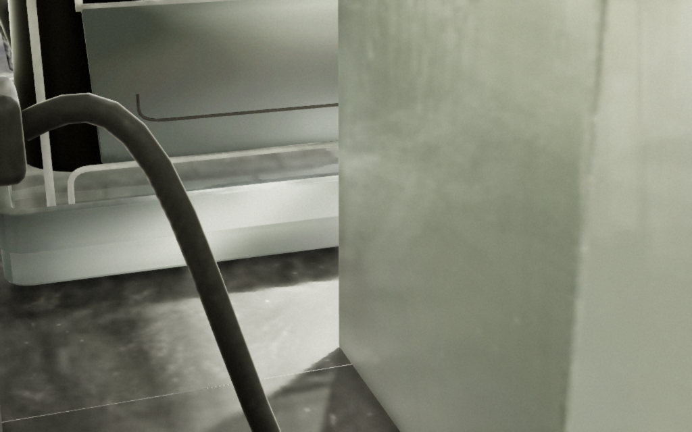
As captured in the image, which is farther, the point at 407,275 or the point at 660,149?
the point at 407,275

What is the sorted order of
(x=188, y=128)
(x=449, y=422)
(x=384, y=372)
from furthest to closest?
(x=188, y=128), (x=384, y=372), (x=449, y=422)

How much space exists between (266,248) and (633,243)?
0.36 m

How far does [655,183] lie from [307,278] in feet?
1.10

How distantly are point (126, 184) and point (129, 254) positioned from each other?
14.0cm

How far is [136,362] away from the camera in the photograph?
52.9 cm

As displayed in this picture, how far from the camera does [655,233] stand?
31.3 cm

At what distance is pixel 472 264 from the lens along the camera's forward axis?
37.7 cm

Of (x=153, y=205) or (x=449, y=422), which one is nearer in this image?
(x=449, y=422)

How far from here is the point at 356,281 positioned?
0.50 meters

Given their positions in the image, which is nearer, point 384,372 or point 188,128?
point 384,372

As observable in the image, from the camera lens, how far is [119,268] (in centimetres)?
62.2

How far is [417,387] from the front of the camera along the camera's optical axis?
44.3 cm

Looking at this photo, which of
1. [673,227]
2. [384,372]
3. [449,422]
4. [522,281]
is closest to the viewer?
[673,227]

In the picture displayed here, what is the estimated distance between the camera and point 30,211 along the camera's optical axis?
597 millimetres

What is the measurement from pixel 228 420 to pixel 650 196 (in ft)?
0.79

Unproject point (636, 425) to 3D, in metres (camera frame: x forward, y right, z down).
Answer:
(0.336, 0.089, 0.065)

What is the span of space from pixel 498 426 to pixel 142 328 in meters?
0.25

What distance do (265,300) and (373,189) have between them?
0.15 metres

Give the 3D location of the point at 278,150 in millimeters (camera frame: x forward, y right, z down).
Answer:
(635, -39, -38)

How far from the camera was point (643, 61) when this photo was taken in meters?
0.29

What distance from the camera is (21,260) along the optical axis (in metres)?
0.60

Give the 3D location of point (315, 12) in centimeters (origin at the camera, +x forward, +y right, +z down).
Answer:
(60.9, -1.7, -11.3)
